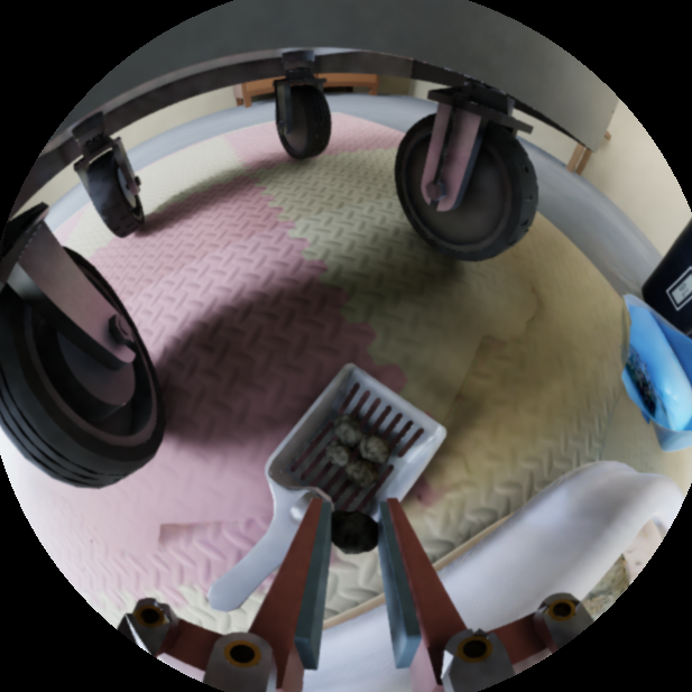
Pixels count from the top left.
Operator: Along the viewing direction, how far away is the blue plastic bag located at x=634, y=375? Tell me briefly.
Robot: 19.3 cm from the camera.
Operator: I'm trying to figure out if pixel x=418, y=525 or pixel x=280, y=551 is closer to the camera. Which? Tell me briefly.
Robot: Pixel x=280, y=551 is nearer the lens.
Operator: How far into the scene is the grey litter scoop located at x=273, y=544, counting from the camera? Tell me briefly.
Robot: Roughly 11.5 cm from the viewpoint.
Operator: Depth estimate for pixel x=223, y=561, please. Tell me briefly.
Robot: Somewhere near 12.5 cm.
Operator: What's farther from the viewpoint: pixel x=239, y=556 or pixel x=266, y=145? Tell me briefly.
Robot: Pixel x=266, y=145 is the farther one.
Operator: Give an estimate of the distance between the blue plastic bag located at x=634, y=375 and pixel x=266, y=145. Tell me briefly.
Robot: About 92.2 cm apart.
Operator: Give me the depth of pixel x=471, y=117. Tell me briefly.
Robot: Somewhere near 12.2 cm.
